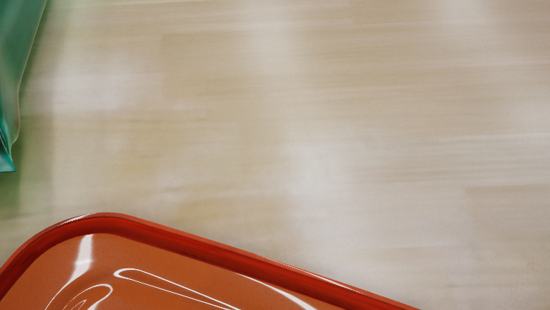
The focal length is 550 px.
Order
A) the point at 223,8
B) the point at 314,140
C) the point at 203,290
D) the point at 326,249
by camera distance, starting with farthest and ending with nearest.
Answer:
the point at 223,8, the point at 314,140, the point at 326,249, the point at 203,290

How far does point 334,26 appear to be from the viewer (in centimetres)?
28.7

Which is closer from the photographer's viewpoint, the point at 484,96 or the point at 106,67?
the point at 484,96

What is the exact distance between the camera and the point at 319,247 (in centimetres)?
20.7

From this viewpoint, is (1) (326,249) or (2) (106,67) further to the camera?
(2) (106,67)

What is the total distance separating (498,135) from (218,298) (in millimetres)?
140

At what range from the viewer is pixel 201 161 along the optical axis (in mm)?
235

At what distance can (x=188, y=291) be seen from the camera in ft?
0.604

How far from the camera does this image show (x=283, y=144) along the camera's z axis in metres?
0.239

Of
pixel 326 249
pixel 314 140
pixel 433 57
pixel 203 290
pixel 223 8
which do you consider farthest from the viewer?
pixel 223 8

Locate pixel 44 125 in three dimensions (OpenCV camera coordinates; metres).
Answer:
(-0.106, -0.014, 0.252)

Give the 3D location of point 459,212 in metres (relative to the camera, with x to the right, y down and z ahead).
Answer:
(0.072, 0.023, 0.214)

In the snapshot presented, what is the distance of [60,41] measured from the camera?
0.288 m

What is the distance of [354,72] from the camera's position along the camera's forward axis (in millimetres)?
265

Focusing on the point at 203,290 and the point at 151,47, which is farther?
the point at 151,47

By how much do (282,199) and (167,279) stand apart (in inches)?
2.28

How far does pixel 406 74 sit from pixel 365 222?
86 mm

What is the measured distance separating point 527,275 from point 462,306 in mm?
28

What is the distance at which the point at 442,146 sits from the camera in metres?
0.235

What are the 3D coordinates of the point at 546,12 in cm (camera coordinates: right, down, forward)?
(14.2, -7.4, 28.7)

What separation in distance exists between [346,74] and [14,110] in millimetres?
150

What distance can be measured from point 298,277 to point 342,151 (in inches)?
2.62

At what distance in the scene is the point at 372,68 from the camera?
26.6 centimetres
